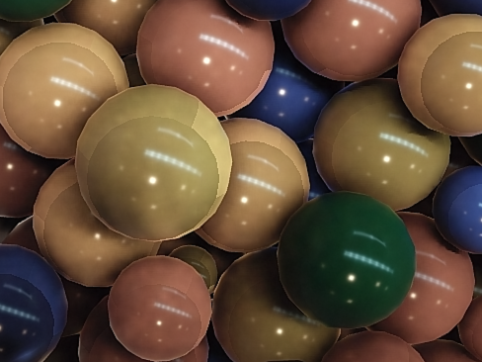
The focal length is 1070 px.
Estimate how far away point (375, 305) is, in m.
0.124
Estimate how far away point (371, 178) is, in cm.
13.1
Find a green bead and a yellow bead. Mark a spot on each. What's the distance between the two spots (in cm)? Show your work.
Green bead: at (341, 245), depth ≈ 12.3 cm
Yellow bead: at (129, 182), depth ≈ 11.8 cm
Difference in the image plane ≈ 2.5 cm
Depth difference = 12.3 - 11.8 = 0.5 cm
Straight-line distance = sqrt(difference in the image plane^2 + depth difference^2) = sqrt(2.5^2 + 0.5^2) = 2.5 cm
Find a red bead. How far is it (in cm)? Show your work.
Location: (139, 307)
Edge pixels: (155, 256), (164, 360)
Size in the image = sqrt((164 - 155)^2 + (360 - 256)^2) = 104 px
Real size ≈ 1.2 cm
Depth = focal length * real size / size in the image = 1070 * 1.2 / 104 = 12.3 cm
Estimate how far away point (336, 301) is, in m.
0.124
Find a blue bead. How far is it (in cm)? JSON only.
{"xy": [18, 304], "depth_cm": 13.0}
